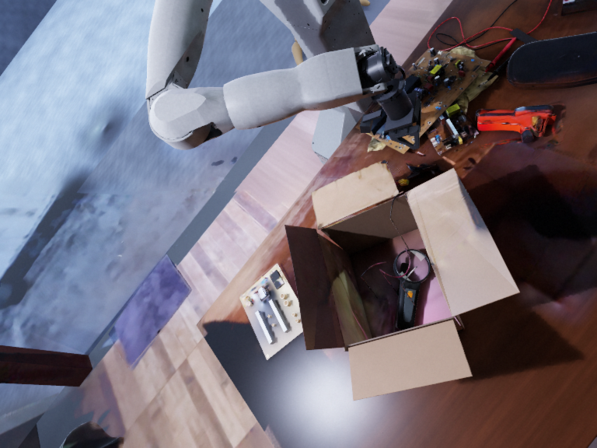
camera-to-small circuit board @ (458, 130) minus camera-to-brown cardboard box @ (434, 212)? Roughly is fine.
approximately 0.24 m
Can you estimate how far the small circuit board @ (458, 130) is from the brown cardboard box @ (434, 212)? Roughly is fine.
approximately 0.37 m
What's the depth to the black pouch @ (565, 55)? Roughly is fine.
approximately 0.78 m
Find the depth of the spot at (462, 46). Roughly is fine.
approximately 0.97 m
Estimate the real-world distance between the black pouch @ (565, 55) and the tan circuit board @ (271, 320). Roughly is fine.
approximately 1.00 m
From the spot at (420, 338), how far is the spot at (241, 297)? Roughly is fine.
approximately 0.61 m
